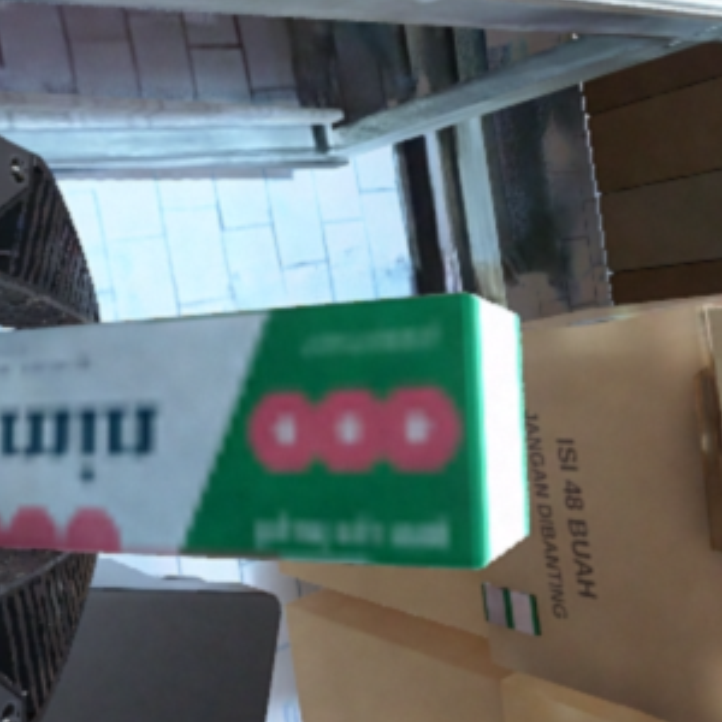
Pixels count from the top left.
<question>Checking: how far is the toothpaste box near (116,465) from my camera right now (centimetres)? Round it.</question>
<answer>16 centimetres from the camera.</answer>
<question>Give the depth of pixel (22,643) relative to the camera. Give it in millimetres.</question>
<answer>Roughly 145 millimetres.</answer>
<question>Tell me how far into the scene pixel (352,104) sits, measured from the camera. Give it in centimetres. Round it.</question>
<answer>Looks like 152 centimetres.</answer>
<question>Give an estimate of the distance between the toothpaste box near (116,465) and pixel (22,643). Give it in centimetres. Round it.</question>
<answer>roughly 3 centimetres</answer>
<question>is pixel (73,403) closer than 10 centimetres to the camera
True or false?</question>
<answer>False</answer>
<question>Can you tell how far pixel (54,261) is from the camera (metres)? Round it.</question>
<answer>The depth is 0.16 metres.</answer>
